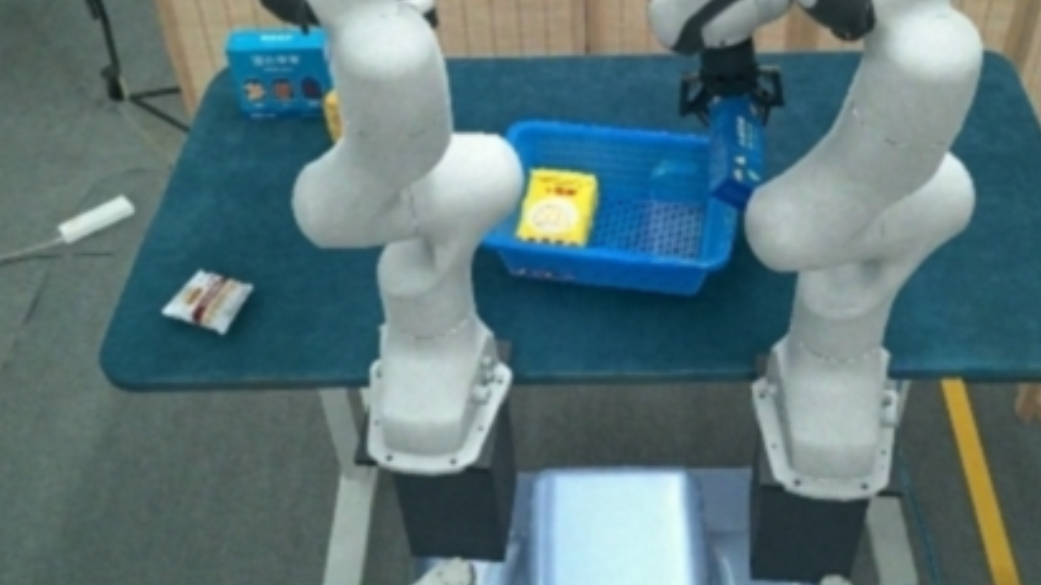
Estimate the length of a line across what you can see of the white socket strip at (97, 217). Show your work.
Physical size ≈ 16.6 cm
Edges: (63, 235), (129, 202)
Size in the image = sqrt((129 - 63)^2 + (235 - 202)^2) = 74 px
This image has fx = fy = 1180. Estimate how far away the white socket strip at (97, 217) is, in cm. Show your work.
Distance = focal length * physical size / size in the image = 1180 * 16.6 / 74 = 264.7 cm
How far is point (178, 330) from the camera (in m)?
1.629
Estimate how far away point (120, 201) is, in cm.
287.2
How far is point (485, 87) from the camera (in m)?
2.015
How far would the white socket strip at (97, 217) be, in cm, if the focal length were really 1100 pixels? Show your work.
Distance = focal length * physical size / size in the image = 1100 * 16.6 / 74 = 246.8 cm
